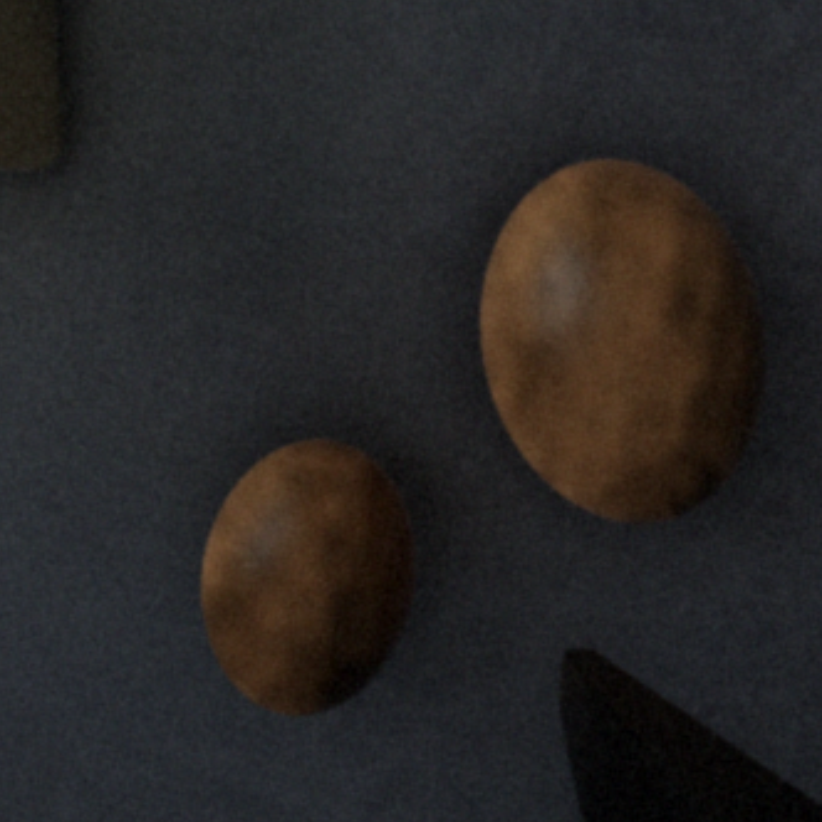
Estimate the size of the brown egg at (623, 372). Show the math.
Real size ≈ 5.4 cm
Endpoints: (623, 160), (623, 521)
Apparent size = 521 - 160 = 361 px
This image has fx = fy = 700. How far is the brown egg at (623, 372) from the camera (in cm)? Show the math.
Distance = focal length × real size / apparent size = 700 × 5.4 / 361 = 10.5 cm
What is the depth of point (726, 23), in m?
0.116
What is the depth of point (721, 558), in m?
0.148
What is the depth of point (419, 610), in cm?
16.9
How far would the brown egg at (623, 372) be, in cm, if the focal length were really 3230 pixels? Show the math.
Distance = focal length × real size / apparent size = 3230 × 5.4 / 361 = 48.3 cm
